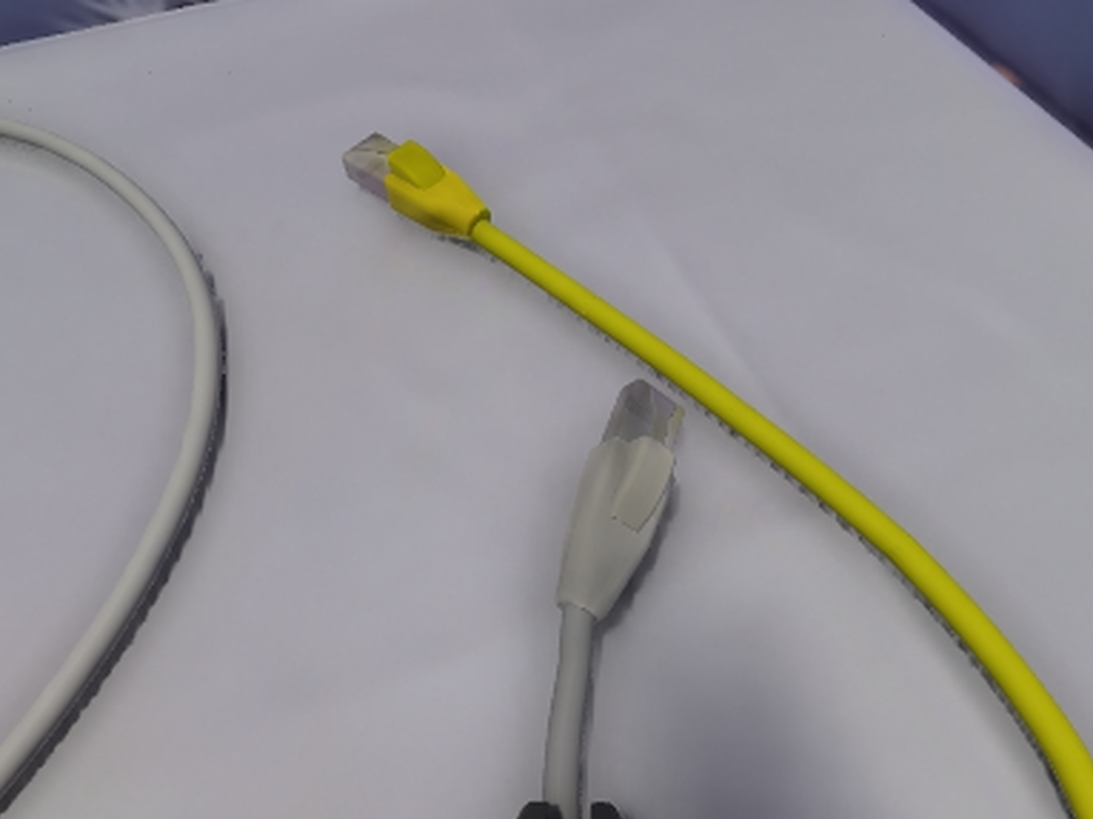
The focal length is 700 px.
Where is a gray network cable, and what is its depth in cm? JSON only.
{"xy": [563, 806], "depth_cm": 9.9}
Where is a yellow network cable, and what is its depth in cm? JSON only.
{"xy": [931, 580], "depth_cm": 11.7}
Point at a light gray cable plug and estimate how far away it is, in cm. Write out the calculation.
Pixel: (640, 426)
Edge pixels: (576, 485), (661, 517)
Size in pixels = sqrt((661 - 576)**2 + (517 - 485)**2) = 91 px
True size ~ 1.5 cm
Depth = focal length * true size / size in pixels = 700 * 1.5 / 91 = 11.5 cm
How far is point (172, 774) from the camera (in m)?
0.11
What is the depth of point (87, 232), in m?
0.16
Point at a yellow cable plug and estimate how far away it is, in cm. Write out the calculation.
Pixel: (389, 169)
Edge pixels: (398, 213), (436, 160)
Size in pixels = sqrt((436 - 398)**2 + (213 - 160)**2) = 65 px
True size ~ 1.6 cm
Depth = focal length * true size / size in pixels = 700 * 1.6 / 65 = 17.2 cm
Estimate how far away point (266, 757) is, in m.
0.11
